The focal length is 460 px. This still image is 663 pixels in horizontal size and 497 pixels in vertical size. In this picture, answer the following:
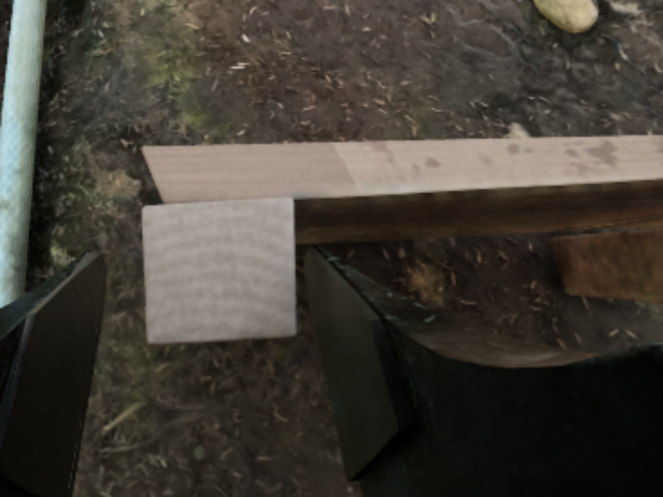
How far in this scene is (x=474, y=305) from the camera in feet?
1.107

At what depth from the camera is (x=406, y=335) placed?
85 millimetres

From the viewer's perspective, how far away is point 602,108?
426mm

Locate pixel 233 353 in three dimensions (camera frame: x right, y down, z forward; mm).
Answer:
(-65, 64, 283)

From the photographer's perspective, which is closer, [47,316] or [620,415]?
[620,415]

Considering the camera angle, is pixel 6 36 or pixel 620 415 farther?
pixel 6 36

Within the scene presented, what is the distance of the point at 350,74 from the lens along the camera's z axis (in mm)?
363

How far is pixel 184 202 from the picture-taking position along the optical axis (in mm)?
124

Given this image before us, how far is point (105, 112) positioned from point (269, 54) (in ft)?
0.438

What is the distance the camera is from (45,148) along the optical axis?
0.955 ft

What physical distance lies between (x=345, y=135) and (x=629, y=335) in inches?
8.84

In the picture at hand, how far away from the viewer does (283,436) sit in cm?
28.3

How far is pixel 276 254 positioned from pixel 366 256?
0.645ft

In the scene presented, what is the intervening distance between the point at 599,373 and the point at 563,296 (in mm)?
334

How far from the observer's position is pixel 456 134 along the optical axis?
1.217 ft

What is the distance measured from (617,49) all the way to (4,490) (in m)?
0.514

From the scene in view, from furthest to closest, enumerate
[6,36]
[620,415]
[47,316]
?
1. [6,36]
2. [47,316]
3. [620,415]

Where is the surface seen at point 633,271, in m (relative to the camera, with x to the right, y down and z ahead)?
(0.149, 0.009, 0.293)

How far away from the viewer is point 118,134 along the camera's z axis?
29.5 cm

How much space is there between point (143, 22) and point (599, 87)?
1.226 feet

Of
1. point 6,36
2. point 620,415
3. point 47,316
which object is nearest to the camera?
point 620,415

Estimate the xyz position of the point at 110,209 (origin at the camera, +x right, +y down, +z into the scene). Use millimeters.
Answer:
(-150, -26, 280)
